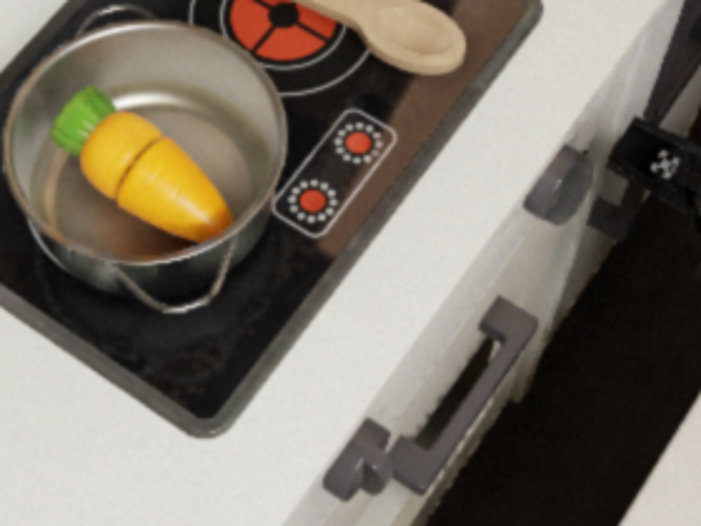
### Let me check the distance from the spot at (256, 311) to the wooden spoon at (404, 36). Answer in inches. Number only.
6.1

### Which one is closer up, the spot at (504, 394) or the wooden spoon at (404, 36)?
wooden spoon at (404, 36)

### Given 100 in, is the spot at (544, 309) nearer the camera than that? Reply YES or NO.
YES

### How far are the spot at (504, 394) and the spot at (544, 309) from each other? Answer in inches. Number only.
4.7

